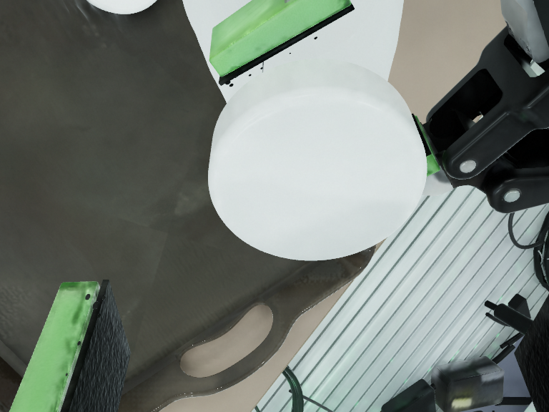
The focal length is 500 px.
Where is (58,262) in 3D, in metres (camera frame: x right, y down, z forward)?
(-0.139, 0.036, 0.322)

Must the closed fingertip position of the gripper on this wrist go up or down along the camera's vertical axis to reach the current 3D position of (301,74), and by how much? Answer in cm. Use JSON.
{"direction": "up", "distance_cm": 4.3}

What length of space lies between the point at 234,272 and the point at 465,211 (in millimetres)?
429

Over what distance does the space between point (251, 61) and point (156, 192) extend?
0.724 ft

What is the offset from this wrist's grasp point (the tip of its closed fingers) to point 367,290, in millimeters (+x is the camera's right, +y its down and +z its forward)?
(116, 98, 569)

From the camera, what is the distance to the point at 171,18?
297 mm

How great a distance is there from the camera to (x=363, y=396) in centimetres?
75.4

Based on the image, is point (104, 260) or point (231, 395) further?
point (231, 395)

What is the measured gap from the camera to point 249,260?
1.265 ft

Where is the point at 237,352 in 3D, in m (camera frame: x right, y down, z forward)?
(-0.031, 0.124, 0.422)

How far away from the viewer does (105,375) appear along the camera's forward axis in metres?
0.085

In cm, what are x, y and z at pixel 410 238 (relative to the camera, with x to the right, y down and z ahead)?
(18.1, 4.3, 66.8)

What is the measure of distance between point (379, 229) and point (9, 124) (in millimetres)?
238

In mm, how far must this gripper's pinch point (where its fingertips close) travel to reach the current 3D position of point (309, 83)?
40

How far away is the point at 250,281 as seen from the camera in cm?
39.4

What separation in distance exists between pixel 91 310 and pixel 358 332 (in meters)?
0.648

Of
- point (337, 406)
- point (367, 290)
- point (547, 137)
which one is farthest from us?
point (337, 406)

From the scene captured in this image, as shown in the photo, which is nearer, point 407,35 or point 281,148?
point 281,148

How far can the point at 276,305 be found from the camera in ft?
1.315

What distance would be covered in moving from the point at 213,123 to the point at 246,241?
0.212 metres

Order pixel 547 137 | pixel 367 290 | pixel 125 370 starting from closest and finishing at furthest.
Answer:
pixel 125 370 → pixel 547 137 → pixel 367 290

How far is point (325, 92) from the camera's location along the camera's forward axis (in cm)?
10.5

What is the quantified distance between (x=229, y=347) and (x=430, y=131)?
303mm

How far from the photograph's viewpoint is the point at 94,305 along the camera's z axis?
8.0cm

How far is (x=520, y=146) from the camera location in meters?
0.166

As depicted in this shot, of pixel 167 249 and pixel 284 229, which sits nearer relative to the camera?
pixel 284 229

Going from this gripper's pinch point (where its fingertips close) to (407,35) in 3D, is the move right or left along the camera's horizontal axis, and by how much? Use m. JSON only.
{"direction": "right", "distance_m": 0.091}
